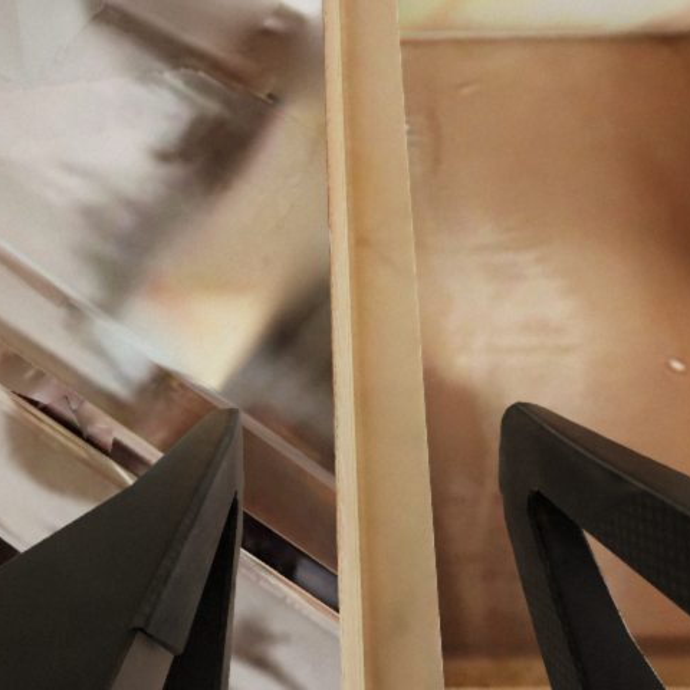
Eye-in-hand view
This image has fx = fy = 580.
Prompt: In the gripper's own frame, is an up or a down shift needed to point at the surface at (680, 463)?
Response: Down

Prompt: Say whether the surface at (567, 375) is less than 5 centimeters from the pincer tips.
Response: No

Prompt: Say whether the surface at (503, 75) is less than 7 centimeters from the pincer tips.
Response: No

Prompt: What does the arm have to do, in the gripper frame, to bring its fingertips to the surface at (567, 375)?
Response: Right by 5.7 centimeters; down by 1.8 centimeters; forward by 4.5 centimeters

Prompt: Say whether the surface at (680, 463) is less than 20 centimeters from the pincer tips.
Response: Yes

